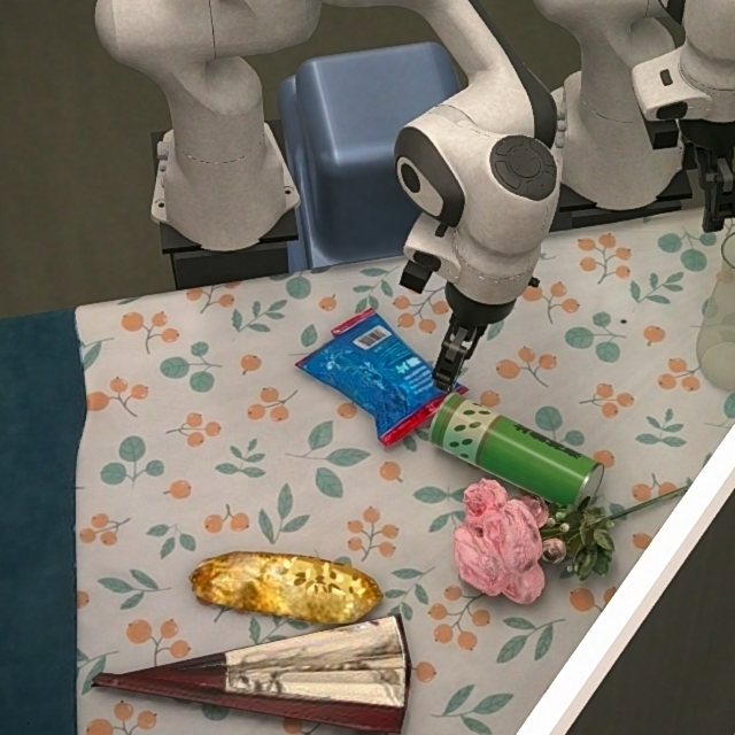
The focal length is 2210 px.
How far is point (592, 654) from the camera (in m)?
1.213
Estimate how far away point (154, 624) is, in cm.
240.8
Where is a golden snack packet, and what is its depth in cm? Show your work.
Pixel: (269, 594)
Edges: (195, 568), (378, 602)
Size in pixels = √((378 − 195)² + (602 − 568)²) = 186 px
True size ≈ 20.6 cm
Depth = focal length × true size ÷ size in pixels = 2210 × 20.6 ÷ 186 = 244.8 cm
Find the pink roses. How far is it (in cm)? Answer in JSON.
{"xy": [498, 538], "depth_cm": 235.5}
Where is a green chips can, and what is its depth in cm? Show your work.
Pixel: (474, 428)
Edges: (435, 414), (596, 492)
Size in pixels = √((596 − 435)² + (492 − 414)²) = 179 px
True size ≈ 20.2 cm
Depth = focal length × true size ÷ size in pixels = 2210 × 20.2 ÷ 179 = 249.4 cm
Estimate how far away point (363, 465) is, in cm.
253.6
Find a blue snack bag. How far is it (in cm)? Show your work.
Pixel: (376, 371)
Edges: (352, 401), (407, 344)
Size in pixels = √((407 − 352)² + (401 − 344)²) = 79 px
True size ≈ 9.8 cm
Depth = focal length × true size ÷ size in pixels = 2210 × 9.8 ÷ 79 = 274.2 cm
